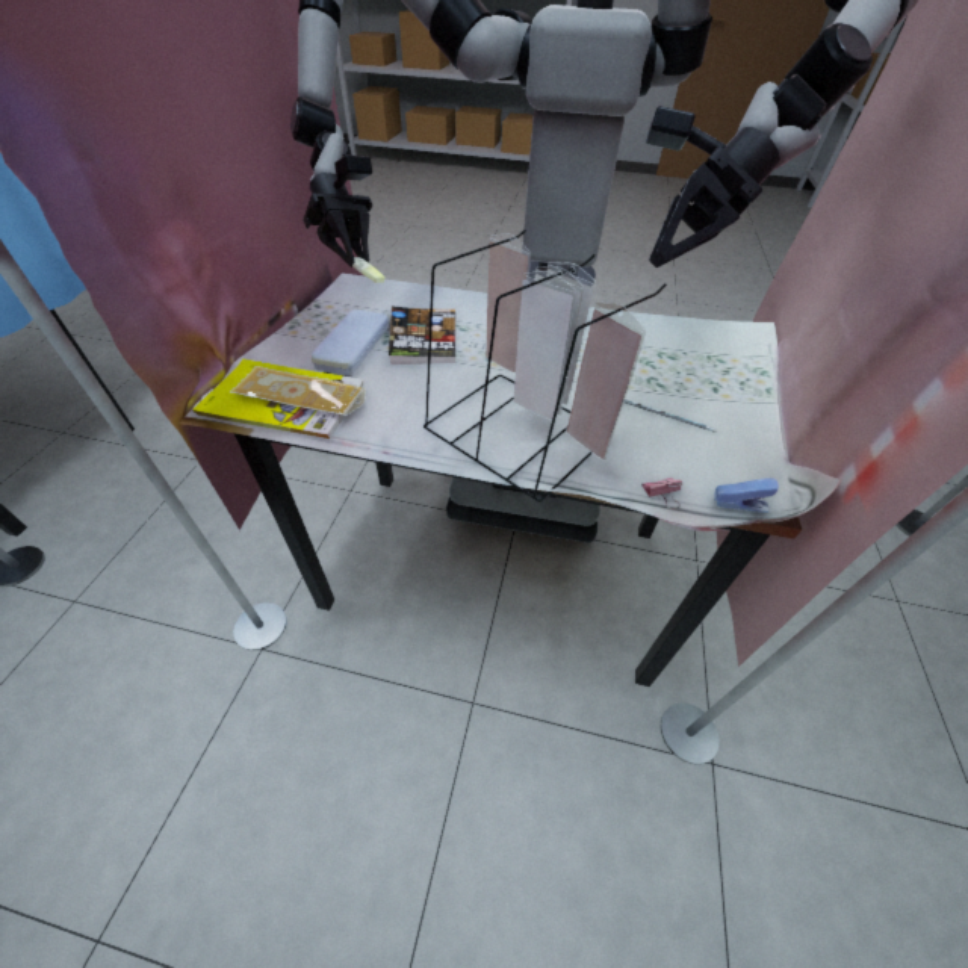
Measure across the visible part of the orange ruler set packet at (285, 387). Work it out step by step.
True size ≈ 24.0 cm
Edges: (240, 379), (364, 402)
Size in the image = √((364 - 240)² + (402 - 379)²) = 126 px
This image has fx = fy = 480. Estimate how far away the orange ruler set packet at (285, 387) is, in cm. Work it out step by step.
Depth = focal length · true size / size in the image = 480 · 24.0 / 126 = 91.4 cm
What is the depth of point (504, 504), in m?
1.477
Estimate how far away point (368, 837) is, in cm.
105.4
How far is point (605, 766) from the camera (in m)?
1.160
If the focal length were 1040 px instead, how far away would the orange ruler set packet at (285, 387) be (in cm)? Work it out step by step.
Depth = focal length · true size / size in the image = 1040 · 24.0 / 126 = 198.1 cm
